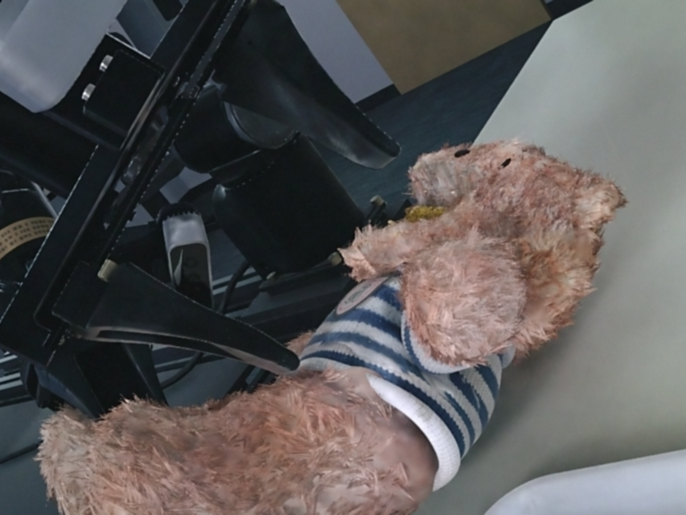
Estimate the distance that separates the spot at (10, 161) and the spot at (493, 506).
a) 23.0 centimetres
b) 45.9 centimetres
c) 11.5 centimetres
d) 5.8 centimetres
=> a) 23.0 centimetres
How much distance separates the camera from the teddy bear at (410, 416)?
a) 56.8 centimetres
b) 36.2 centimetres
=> b) 36.2 centimetres
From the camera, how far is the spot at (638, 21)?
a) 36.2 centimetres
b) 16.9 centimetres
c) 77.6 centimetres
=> c) 77.6 centimetres
